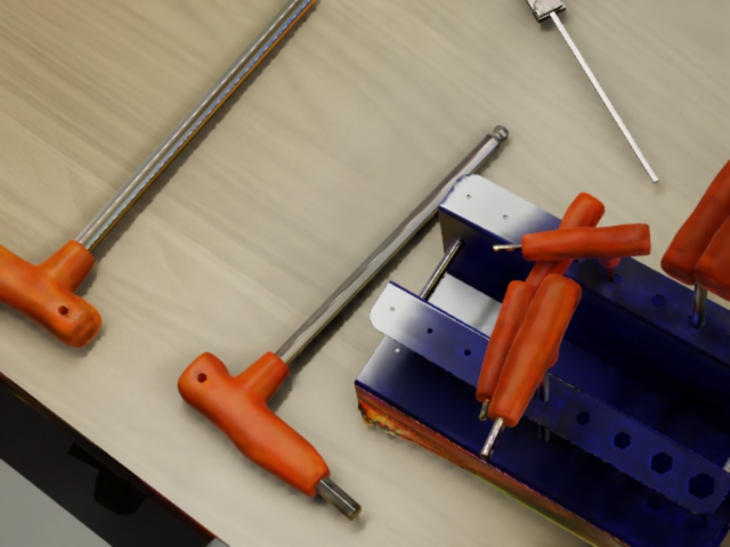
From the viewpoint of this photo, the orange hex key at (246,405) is 128 cm away.
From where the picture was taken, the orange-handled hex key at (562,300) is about 115 cm away.
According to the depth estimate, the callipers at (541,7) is 136 cm from the camera.
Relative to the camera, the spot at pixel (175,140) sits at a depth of 135 cm.
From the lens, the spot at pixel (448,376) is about 127 cm away.
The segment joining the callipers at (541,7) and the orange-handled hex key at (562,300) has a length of 27 cm.
